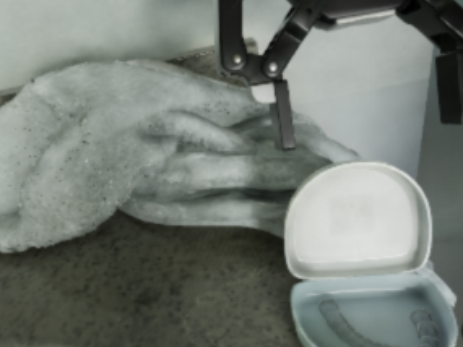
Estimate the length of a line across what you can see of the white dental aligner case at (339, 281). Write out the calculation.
Actual size ≈ 7.7 cm
Endpoints: (291, 293), (427, 261)
Size in the image = √((427 - 291)² + (293 - 261)²) = 140 px
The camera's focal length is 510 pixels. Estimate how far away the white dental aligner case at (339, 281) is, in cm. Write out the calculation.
Distance = focal length · actual size / size in the image = 510 · 7.7 / 140 = 28.1 cm
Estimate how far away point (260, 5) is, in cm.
46.6
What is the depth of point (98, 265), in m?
0.364
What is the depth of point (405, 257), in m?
0.299
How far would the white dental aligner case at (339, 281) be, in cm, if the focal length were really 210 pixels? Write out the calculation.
Distance = focal length · actual size / size in the image = 210 · 7.7 / 140 = 11.6 cm
